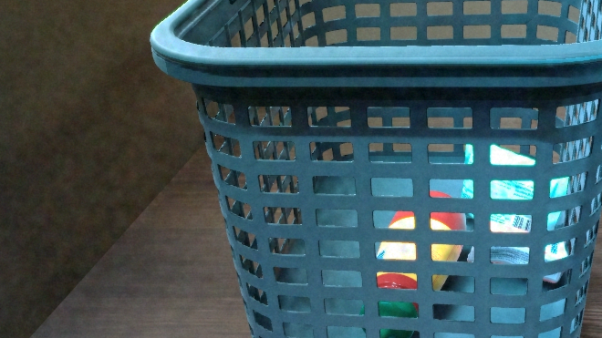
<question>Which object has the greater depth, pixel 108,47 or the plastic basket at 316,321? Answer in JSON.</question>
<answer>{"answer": "pixel 108,47"}</answer>
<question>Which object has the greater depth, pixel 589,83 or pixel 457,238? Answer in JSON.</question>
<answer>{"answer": "pixel 457,238"}</answer>
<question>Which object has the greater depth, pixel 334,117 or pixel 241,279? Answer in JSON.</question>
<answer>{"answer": "pixel 334,117"}</answer>
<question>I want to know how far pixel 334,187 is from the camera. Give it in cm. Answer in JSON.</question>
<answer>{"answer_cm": 93.8}</answer>
